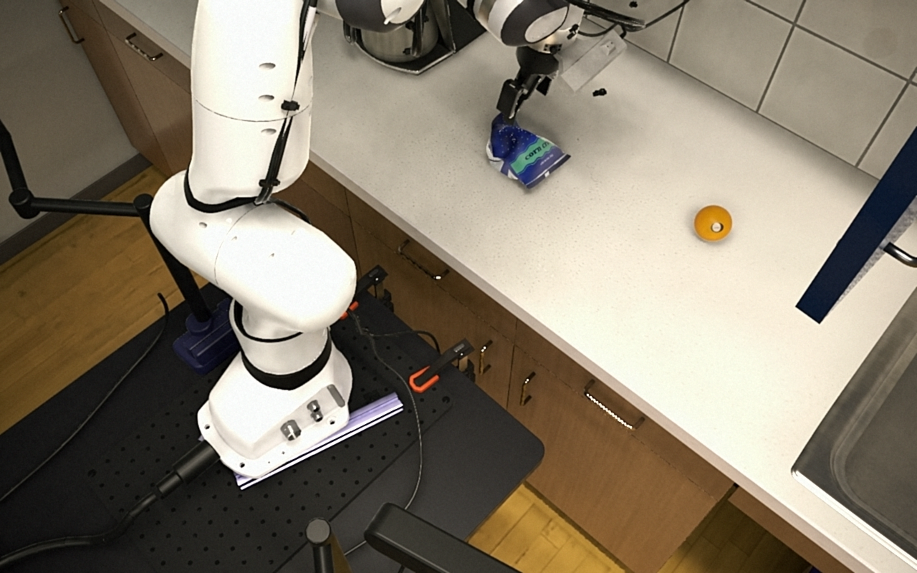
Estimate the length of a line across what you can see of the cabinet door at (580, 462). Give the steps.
Real size: about 42.9 cm
Endpoints: (508, 406), (682, 541)
Apparent size = sqrt((682 - 508)^2 + (541 - 406)^2) = 220 px
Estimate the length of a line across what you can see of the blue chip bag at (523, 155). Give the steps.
Real size: about 12.6 cm
Endpoints: (490, 135), (551, 173)
Apparent size = sqrt((551 - 490)^2 + (173 - 135)^2) = 72 px
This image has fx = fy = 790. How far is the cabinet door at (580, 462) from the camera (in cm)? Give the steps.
Distance = focal length * real size / apparent size = 790 * 42.9 / 220 = 154.1 cm
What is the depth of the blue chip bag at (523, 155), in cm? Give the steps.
Distance = focal length * real size / apparent size = 790 * 12.6 / 72 = 138.2 cm
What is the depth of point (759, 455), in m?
1.122
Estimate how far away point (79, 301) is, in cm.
229.1
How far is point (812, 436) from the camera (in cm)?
113.6
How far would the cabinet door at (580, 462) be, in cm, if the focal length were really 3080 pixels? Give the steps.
Distance = focal length * real size / apparent size = 3080 * 42.9 / 220 = 600.6 cm
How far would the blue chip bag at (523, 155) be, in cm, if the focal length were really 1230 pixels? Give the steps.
Distance = focal length * real size / apparent size = 1230 * 12.6 / 72 = 215.2 cm
